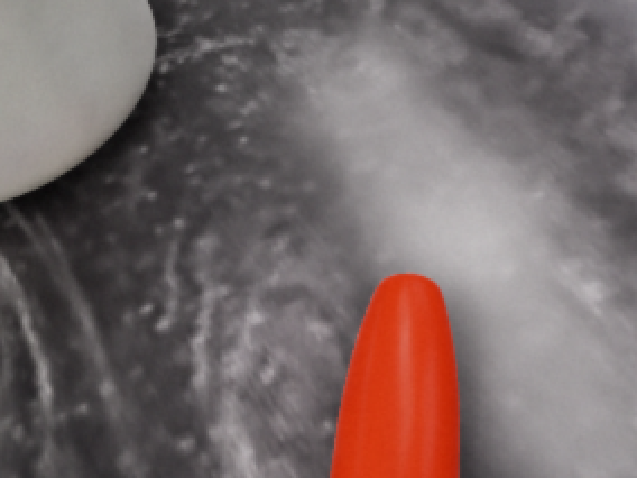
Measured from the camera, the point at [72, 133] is 18.1 centimeters away.
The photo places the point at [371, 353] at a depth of 13.5 centimeters.
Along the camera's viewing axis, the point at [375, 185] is 18.0 centimeters out.
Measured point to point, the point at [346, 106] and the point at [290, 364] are 7.5 centimeters apart.
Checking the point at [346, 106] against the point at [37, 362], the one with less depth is the point at [37, 362].
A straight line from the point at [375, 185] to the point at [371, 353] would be 5.6 centimeters long.
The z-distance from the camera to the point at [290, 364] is 15.4 centimeters.
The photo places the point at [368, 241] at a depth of 17.0 centimeters.
